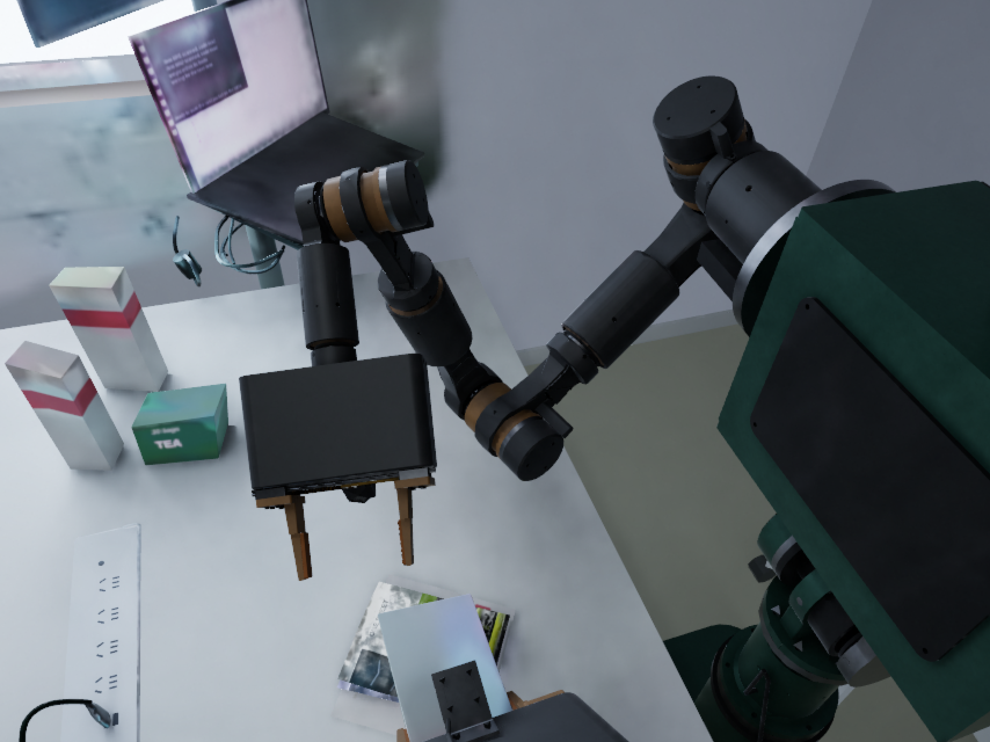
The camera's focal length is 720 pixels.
Comparing how far the green carton at pixel x=177, y=412 and the flat packet at pixel x=386, y=714 are from the camera, the nearer is the flat packet.
The vector from the laptop at pixel x=234, y=55 to the green carton at pixel x=177, y=412 has a length of 0.617m.
Seen from the camera, the laptop lies at a depth of 1.151m.
Side to side, the width of the green carton at pixel x=177, y=412 is about 0.125m.
The black cable at pixel x=99, y=711 and the flat packet at pixel x=386, y=714 are 0.283m apart.
